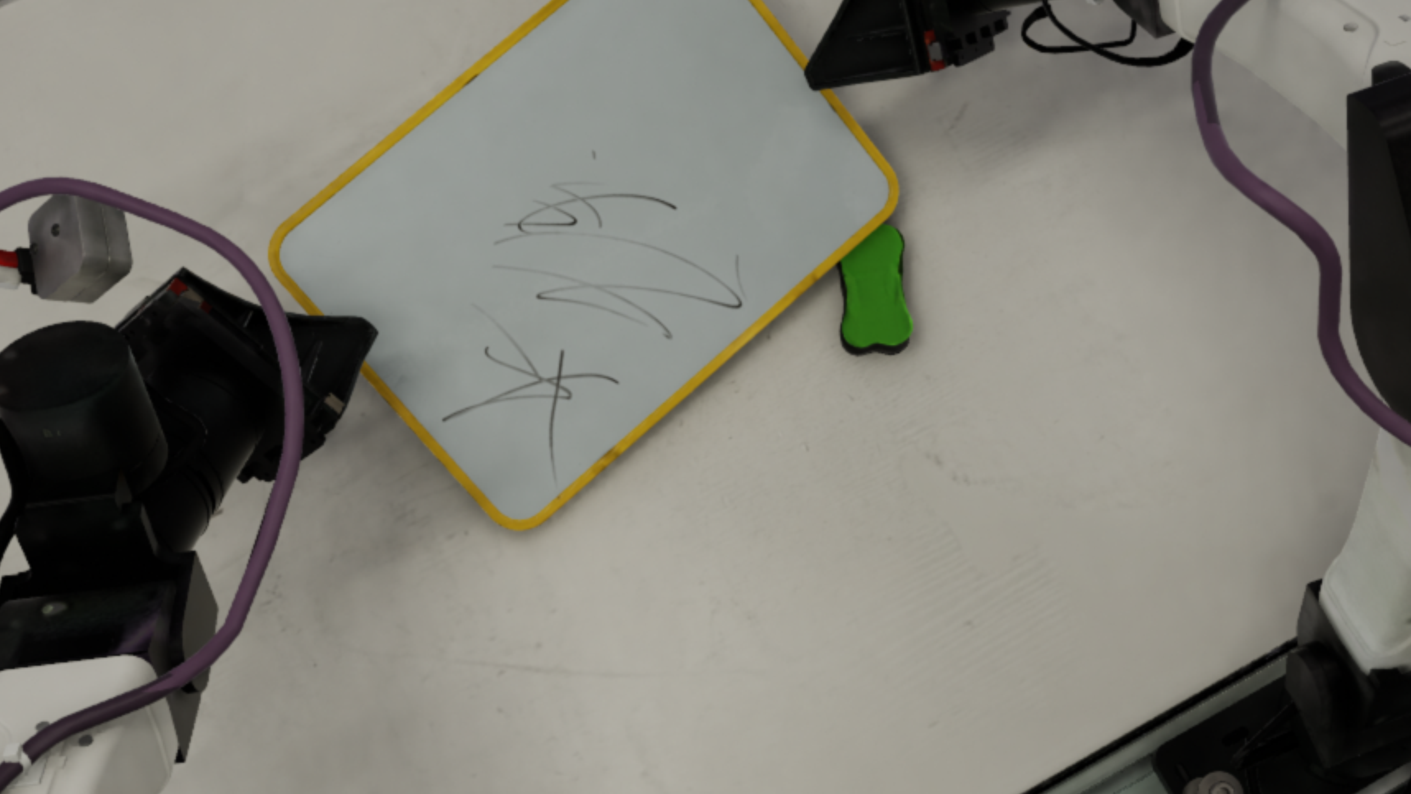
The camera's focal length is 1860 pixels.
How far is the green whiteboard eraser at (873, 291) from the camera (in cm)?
108.8
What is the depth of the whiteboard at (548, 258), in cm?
103.3
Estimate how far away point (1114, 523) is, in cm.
103.1
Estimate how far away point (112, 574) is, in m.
0.75
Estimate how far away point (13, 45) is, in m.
1.11
